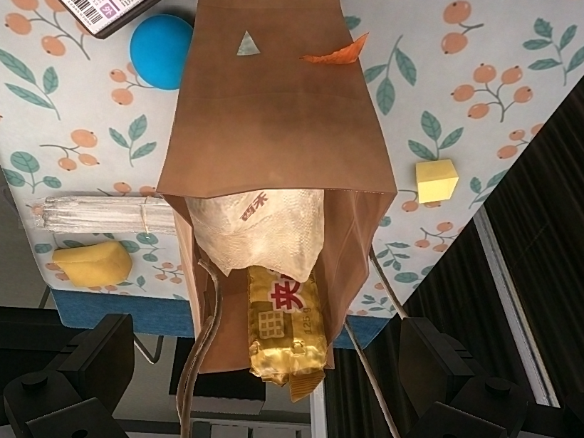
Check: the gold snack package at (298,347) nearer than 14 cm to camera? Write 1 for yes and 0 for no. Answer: 0
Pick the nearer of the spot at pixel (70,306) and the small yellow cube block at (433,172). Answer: small yellow cube block at (433,172)
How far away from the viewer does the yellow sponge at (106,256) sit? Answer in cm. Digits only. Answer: 61.8
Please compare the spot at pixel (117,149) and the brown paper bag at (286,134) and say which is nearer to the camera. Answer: brown paper bag at (286,134)
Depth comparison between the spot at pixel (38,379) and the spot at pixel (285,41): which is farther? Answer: spot at pixel (285,41)
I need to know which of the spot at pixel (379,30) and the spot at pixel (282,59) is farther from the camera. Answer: spot at pixel (379,30)
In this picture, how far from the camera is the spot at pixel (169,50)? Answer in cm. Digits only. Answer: 35.8
